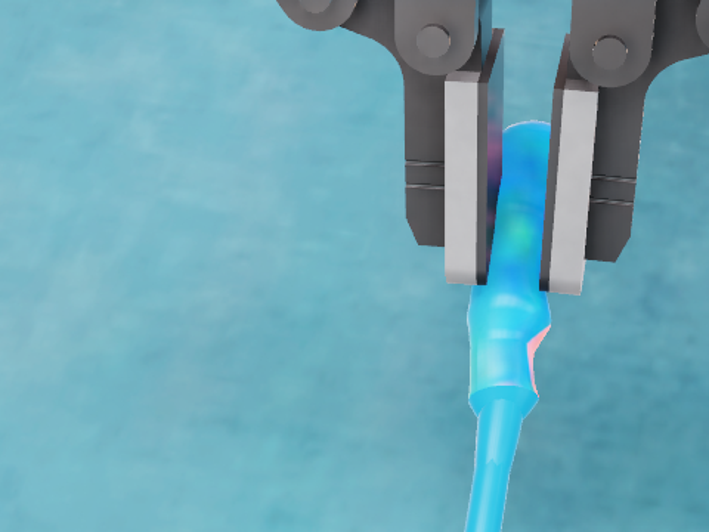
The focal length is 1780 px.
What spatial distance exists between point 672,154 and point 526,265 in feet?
0.326

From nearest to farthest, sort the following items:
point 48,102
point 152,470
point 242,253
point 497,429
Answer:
point 497,429 < point 152,470 < point 242,253 < point 48,102

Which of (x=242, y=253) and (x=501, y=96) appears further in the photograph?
(x=242, y=253)

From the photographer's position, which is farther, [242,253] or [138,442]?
[242,253]

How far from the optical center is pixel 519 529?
33.0 cm

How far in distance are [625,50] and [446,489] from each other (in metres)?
0.109

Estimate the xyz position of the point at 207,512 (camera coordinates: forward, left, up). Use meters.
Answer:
(0.337, 0.028, -0.047)

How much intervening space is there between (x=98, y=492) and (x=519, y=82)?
13.0 centimetres

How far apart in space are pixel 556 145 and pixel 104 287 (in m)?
0.130

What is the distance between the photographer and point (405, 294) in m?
0.362

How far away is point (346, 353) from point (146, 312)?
43mm

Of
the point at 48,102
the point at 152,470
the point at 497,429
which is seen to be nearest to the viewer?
the point at 497,429

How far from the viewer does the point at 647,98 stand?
1.265 ft

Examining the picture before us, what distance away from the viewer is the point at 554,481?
1.098ft

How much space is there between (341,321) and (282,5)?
0.106m

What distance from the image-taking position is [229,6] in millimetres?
411

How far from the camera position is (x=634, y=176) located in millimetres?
275

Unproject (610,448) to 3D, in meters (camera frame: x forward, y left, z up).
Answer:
(0.338, -0.049, -0.035)

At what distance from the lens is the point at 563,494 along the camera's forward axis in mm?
333

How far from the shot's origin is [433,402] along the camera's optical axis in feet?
1.137

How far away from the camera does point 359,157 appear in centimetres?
38.3

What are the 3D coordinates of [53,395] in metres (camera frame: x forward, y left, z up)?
(0.355, 0.060, -0.026)

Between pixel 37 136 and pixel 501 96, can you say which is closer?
pixel 501 96
